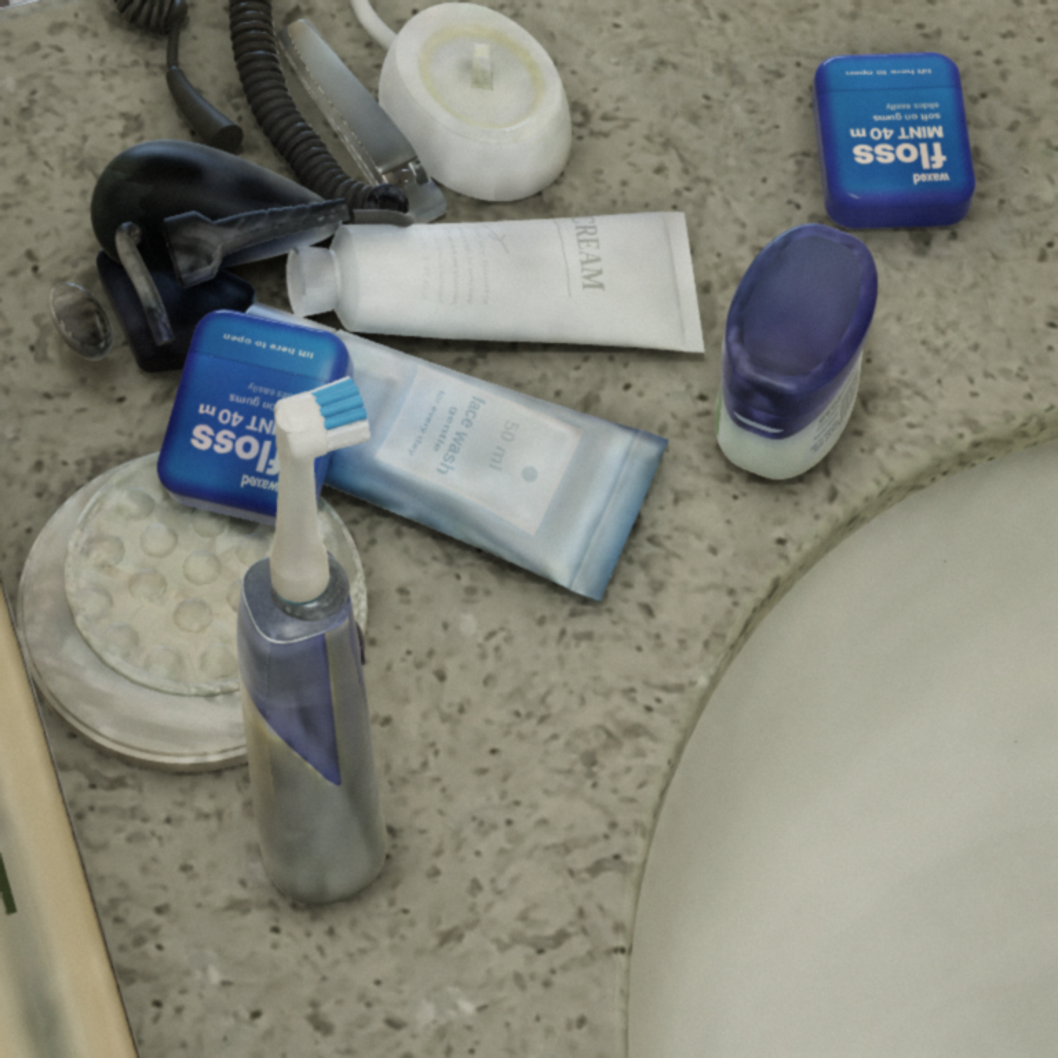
Estimate the physical length of the white tube @ (423, 278) from the picture. (Unit: mm) Answer in a sentence. In real life, the white tube @ (423, 278) is about 101 mm long.
Check whether the width of the white tube @ (423, 278) is under 20 mm. no
how long the toiletry bottle @ (830, 280) in real life
(Unit: mm) Answer in a sentence. The span of the toiletry bottle @ (830, 280) along its longest direction is 69 mm.
Which one is more in the foreground, the electric toothbrush @ (302, 668) or the nail clipper @ (339, 105)? Answer in a sentence. Comparing the electric toothbrush @ (302, 668) with the nail clipper @ (339, 105), the nearer to the camera is the electric toothbrush.
Tell me the distance between the white tube @ (423, 278) and the electric toothbrush @ (302, 668). (Unit: mm) Answer in a sentence. Measured point to point, the white tube @ (423, 278) and the electric toothbrush @ (302, 668) are 202 mm apart.
